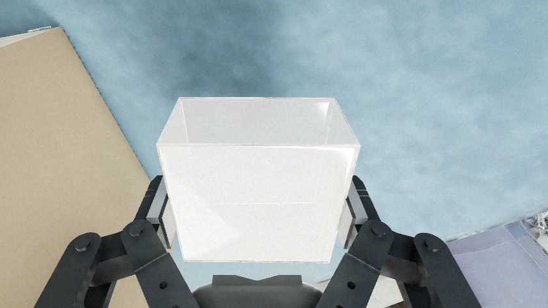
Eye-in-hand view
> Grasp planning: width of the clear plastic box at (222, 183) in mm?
I'd estimate 81 millimetres.
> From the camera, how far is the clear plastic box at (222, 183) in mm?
Depth: 122 millimetres.
